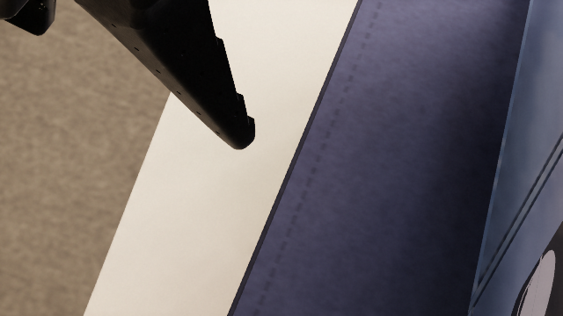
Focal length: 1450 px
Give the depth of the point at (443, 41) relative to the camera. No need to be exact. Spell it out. Eighty-seven centimetres
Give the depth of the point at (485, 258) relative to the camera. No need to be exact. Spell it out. Seventy centimetres
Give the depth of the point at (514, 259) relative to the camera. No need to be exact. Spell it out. Sixty-three centimetres
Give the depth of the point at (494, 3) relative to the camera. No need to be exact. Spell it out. Ninety centimetres
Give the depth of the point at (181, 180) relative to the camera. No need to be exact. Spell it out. Seventy-eight centimetres
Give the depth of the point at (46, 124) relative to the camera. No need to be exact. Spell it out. One hundred sixty-eight centimetres
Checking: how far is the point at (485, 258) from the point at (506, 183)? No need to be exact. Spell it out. Four centimetres
